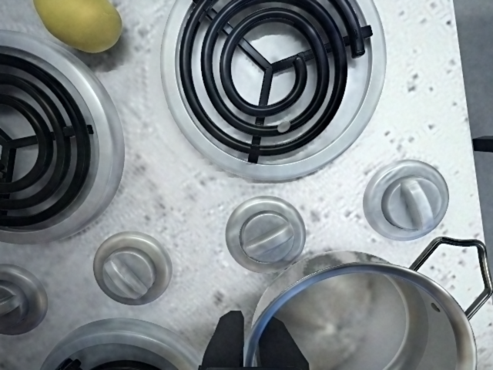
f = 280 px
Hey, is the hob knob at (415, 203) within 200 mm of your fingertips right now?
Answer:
Yes
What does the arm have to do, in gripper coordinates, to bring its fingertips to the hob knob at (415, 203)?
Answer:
Right 98 mm, up 58 mm, forward 34 mm
